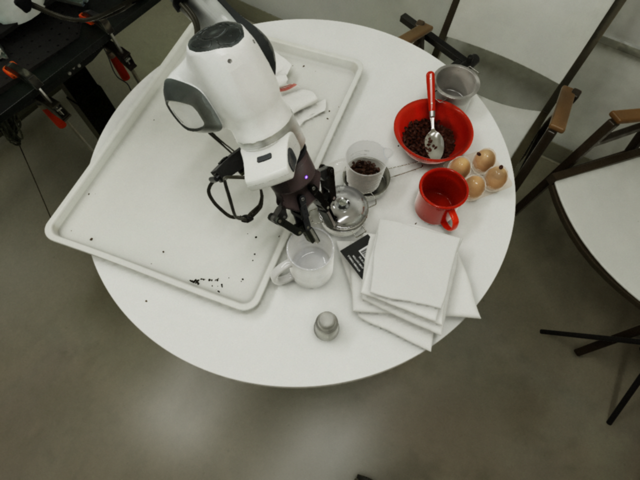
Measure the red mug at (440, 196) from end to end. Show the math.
Real size ≈ 11.2 cm
Endpoints: (431, 224), (450, 169)
Size in pixels = √((450 - 431)² + (224 - 169)²) = 58 px
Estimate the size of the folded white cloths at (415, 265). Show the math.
Real size ≈ 13.4 cm
Endpoints: (373, 254), (450, 274)
Size in pixels = √((450 - 373)² + (274 - 254)²) = 80 px
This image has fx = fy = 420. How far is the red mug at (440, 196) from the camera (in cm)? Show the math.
Depth = focal length × real size / size in pixels = 420 × 11.2 / 58 = 81.1 cm
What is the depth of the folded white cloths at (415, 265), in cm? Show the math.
Depth = focal length × real size / size in pixels = 420 × 13.4 / 80 = 70.3 cm
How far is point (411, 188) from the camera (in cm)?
86.6
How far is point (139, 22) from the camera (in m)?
2.12
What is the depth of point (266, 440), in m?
1.31
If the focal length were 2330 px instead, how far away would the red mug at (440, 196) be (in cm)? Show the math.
Depth = focal length × real size / size in pixels = 2330 × 11.2 / 58 = 449.9 cm
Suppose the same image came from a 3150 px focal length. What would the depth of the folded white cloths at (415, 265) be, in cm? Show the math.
Depth = focal length × real size / size in pixels = 3150 × 13.4 / 80 = 527.6 cm
